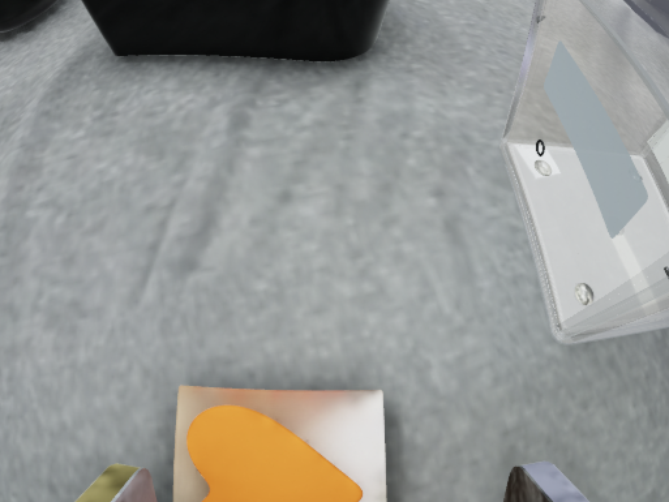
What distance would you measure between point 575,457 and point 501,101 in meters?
0.143

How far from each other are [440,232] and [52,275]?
133mm

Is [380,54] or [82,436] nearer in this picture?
[82,436]

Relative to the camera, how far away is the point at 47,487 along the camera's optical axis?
87 mm

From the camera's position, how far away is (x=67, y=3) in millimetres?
213

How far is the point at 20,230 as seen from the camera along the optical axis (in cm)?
12.6

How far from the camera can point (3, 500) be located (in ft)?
0.269

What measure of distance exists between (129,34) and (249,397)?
0.172 meters

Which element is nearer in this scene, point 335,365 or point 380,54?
point 335,365

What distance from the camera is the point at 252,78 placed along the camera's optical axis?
16.3cm

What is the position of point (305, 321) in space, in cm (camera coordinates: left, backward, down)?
(0.8, -11.6, 2.0)

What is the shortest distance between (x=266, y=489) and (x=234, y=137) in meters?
0.116

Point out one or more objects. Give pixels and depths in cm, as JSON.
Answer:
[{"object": "clear box", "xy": [608, 237], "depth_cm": 8.0}]

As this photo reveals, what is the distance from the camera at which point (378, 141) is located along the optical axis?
0.148 metres

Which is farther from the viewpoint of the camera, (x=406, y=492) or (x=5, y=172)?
(x=5, y=172)

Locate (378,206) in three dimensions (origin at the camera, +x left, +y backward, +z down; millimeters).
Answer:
(-15, -135, -15)

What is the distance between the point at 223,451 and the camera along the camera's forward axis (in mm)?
78

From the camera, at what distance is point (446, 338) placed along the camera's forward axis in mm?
115
